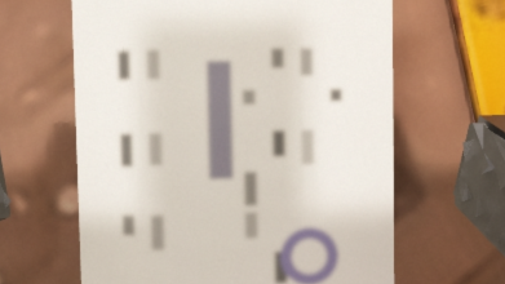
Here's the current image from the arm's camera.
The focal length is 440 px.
Prompt: Tell me whether the point at (134, 111) is left or right of the end effector. Reply in plain English.
Response: Left, as far as I can tell.

Prompt: For the fingers to point straight at the point at (238, 7), how much horizontal and vertical travel is needed (centimeters)? No need to be exact. Reply in plain English.
Response: About 0 centimeters to the right and 2 centimeters up.

